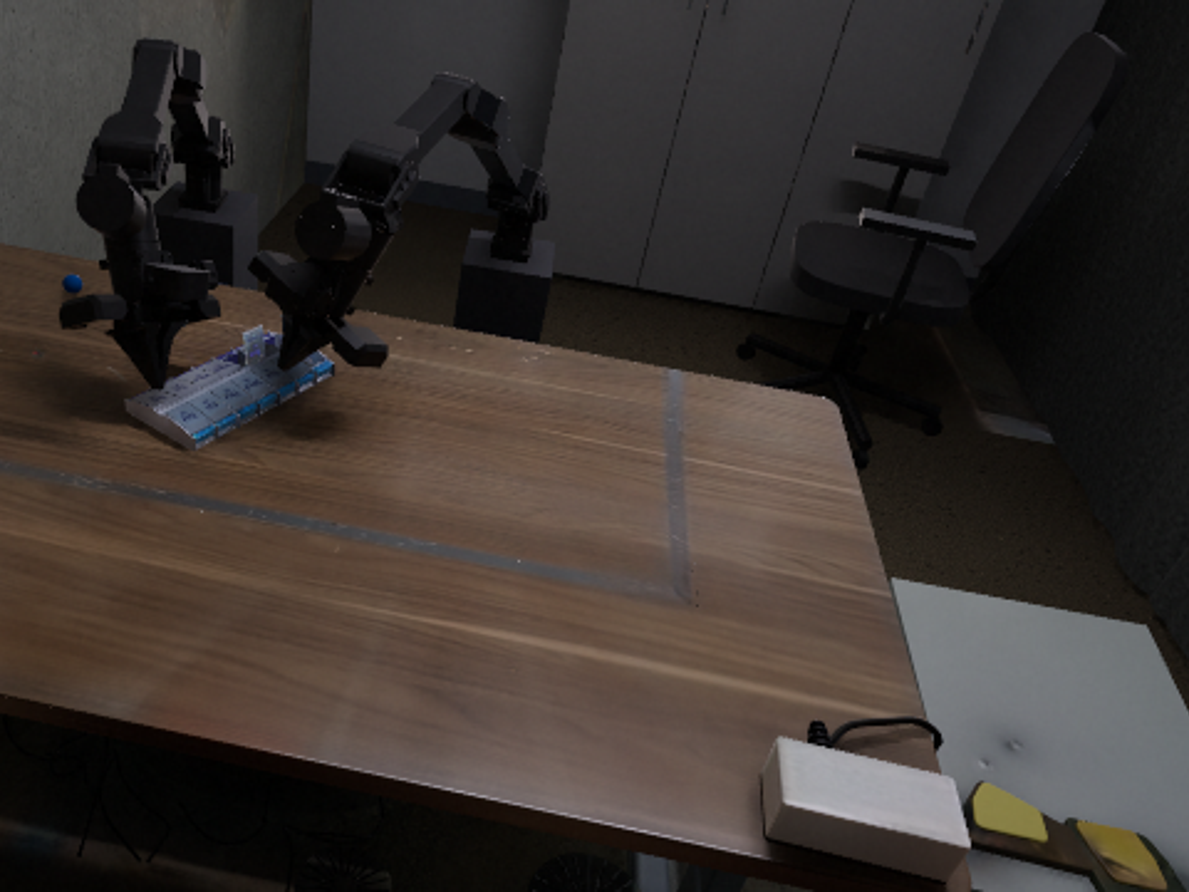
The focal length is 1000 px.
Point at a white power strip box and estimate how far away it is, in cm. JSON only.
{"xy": [803, 784], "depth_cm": 74.7}
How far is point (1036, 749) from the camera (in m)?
1.610
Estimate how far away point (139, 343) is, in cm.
108.1
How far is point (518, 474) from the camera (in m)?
1.106
